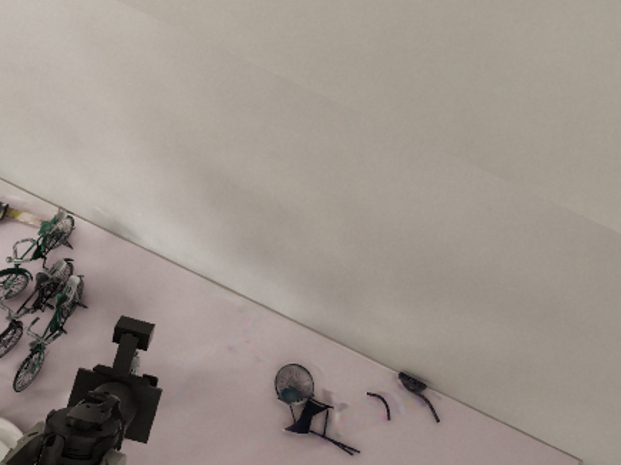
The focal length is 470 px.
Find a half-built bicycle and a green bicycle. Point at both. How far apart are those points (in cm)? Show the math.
Half-built bicycle: at (289, 395), depth ≈ 76.1 cm
Green bicycle: at (62, 300), depth ≈ 68.2 cm
Difference in the image plane ≈ 37.5 cm
Depth difference = 76.1 - 68.2 = 7.9 cm
Straight-line distance = √(difference in the image plane² + depth difference²) = √(37.5² + 7.9²) = 38.3 cm
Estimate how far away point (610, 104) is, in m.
0.33
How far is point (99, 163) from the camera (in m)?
0.68
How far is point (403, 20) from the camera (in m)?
0.34
